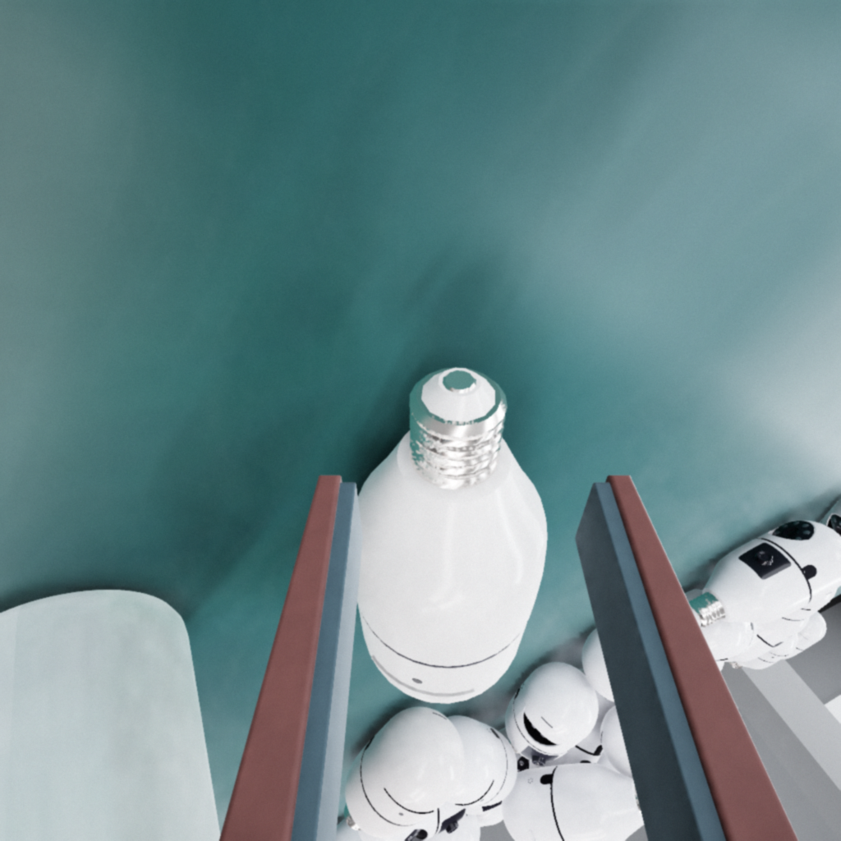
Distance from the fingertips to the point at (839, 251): 8.4 in.
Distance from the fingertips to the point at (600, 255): 3.8 in.
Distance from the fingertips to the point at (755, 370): 8.7 in.
